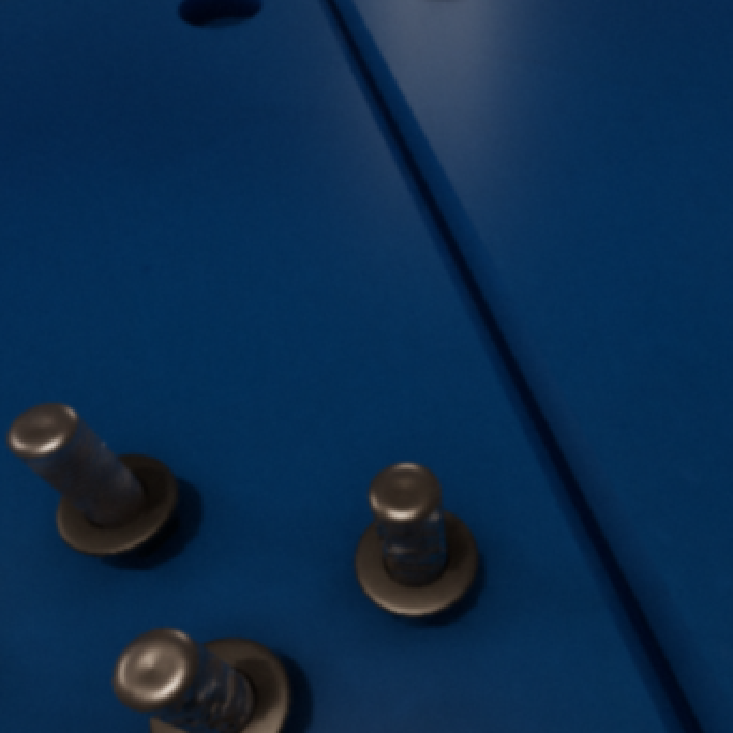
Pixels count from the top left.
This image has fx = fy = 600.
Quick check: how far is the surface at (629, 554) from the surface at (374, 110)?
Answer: 24.9 centimetres
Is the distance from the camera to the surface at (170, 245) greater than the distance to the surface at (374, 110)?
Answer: no
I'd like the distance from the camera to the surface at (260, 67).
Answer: 36.3 centimetres
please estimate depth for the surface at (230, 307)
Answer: 24.7 centimetres
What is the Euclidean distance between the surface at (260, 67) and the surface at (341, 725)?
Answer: 32.2 centimetres
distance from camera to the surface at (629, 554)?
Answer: 15.9 centimetres
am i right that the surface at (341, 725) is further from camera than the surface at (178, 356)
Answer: no
